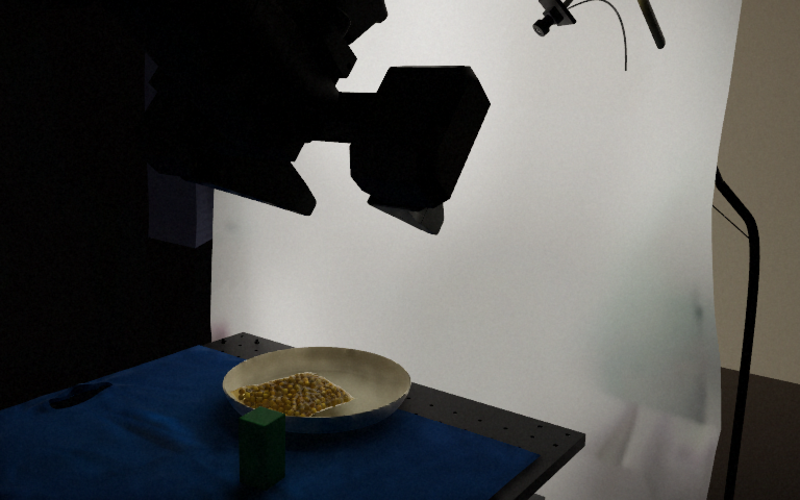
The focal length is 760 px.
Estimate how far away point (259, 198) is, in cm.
41.9
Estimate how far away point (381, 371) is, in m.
0.870
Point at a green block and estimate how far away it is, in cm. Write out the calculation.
Location: (261, 435)
Edges: (261, 406), (261, 489)
Apparent size = 489 - 406 = 83 px
Physical size ≈ 6.8 cm
Distance from the camera = focal length · physical size / apparent size = 760 · 6.8 / 83 = 62.3 cm
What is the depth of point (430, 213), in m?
0.379
